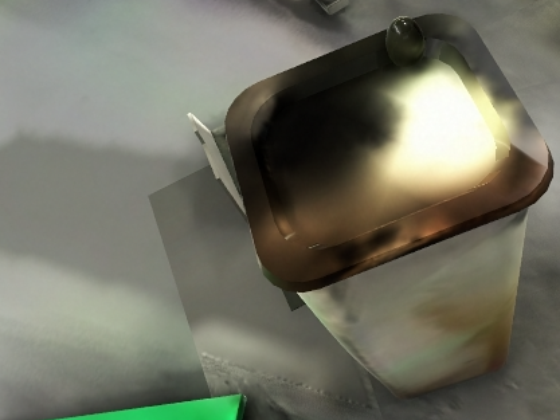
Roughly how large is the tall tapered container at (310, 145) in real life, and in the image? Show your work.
True size ~ 12.7 cm
Edges: (241, 198), (515, 92)
Apparent size = sqrt((515 - 241)**2 + (198 - 92)**2) = 294 px
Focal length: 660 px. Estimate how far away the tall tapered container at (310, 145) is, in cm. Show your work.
Depth = focal length * true size / apparent size = 660 * 12.7 / 294 = 28.5 cm
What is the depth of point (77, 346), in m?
0.618
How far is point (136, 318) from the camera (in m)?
0.616
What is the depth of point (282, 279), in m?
0.269
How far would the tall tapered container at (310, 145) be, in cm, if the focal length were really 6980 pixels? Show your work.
Depth = focal length * true size / apparent size = 6980 * 12.7 / 294 = 301.5 cm
